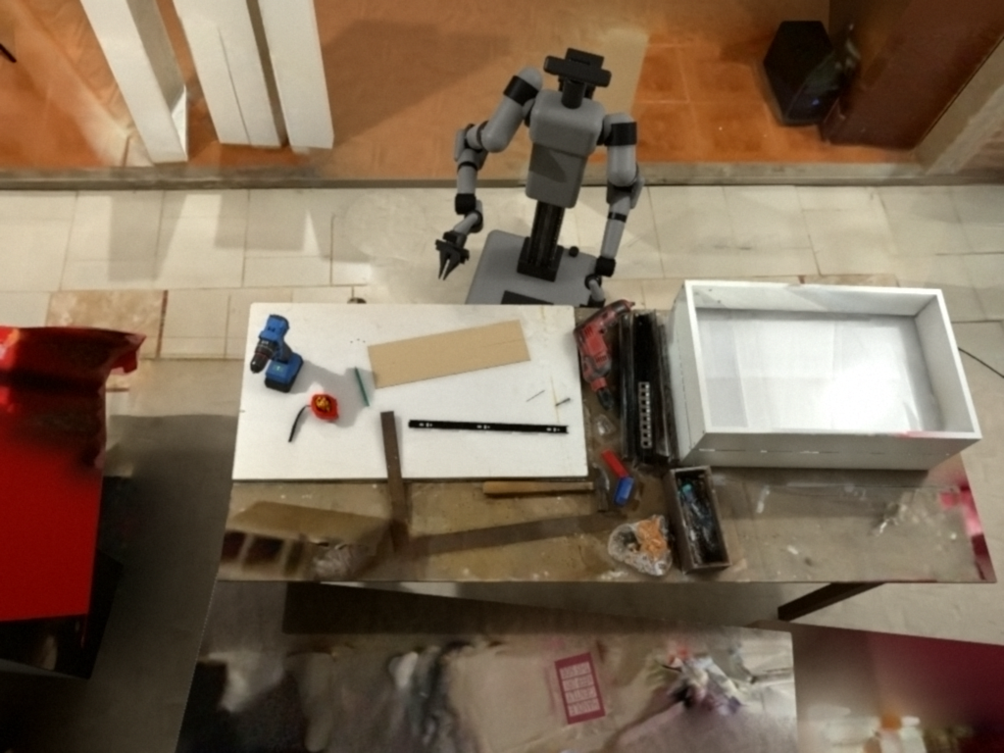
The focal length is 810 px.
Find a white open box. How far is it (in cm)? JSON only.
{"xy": [824, 347], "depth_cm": 232.8}
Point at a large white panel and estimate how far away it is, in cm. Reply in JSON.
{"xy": [262, 456], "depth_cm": 216.8}
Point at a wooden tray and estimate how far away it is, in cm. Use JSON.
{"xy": [701, 541], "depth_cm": 213.6}
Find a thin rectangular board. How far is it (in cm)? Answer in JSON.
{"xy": [416, 361], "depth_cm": 232.1}
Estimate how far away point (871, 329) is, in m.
2.366
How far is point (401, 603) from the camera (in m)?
2.242
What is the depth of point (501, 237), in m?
3.261
